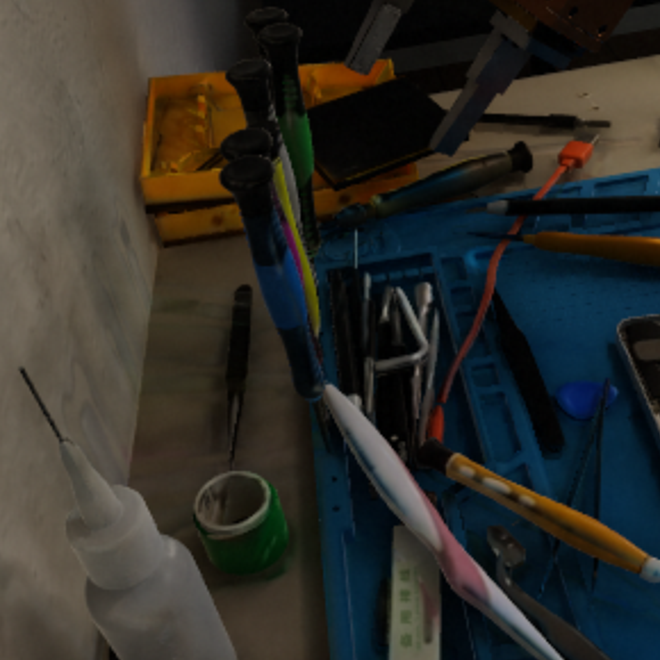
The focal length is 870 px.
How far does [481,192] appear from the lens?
506 mm

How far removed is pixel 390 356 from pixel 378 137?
0.510ft

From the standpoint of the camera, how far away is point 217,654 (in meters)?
0.269

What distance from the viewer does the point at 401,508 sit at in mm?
312

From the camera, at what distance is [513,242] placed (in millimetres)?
454

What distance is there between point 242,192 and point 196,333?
192 mm

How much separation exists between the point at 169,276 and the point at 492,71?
0.656 ft

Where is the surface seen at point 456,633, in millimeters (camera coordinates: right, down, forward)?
(43, 103, 287)

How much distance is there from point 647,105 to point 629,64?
6.0 cm

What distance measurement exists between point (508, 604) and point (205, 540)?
0.367ft

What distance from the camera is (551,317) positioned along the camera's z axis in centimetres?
40.8

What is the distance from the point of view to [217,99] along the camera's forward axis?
558mm

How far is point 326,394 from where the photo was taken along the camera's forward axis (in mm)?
368

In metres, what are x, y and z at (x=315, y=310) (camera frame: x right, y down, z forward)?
(-0.006, -0.007, 0.361)

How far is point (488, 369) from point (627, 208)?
13.0cm

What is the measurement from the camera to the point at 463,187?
1.608ft

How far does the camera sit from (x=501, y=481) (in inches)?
12.29

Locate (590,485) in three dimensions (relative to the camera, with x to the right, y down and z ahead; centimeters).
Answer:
(10.0, 6.0, 32.8)
